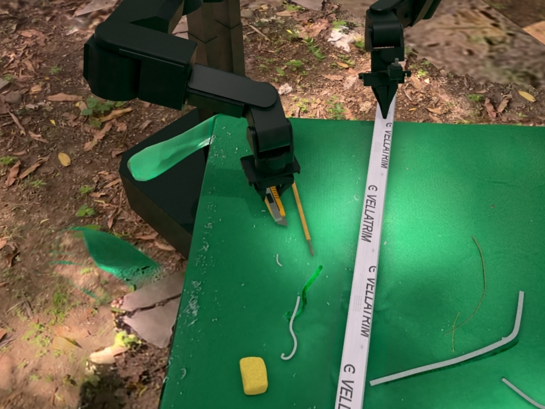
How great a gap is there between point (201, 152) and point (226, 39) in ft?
1.679

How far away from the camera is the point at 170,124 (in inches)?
82.97

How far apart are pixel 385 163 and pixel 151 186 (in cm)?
99.2

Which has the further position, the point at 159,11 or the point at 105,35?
the point at 159,11

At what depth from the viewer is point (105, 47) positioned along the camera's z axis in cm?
91.0

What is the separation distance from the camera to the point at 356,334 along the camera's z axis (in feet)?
2.997

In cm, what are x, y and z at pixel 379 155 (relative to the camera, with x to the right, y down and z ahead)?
(22.5, -10.2, 117.2)

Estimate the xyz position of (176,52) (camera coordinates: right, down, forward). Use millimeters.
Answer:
(-159, -252, 928)

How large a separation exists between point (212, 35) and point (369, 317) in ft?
3.086

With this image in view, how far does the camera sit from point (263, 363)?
0.889 metres

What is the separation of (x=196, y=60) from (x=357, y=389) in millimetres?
1082

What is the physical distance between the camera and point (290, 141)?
99.0 centimetres

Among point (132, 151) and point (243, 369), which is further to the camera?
point (132, 151)

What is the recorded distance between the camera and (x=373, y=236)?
103.9 centimetres

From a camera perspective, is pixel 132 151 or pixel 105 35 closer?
pixel 105 35

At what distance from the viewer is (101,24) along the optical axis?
933 millimetres

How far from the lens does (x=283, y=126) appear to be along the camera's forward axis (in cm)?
96.6
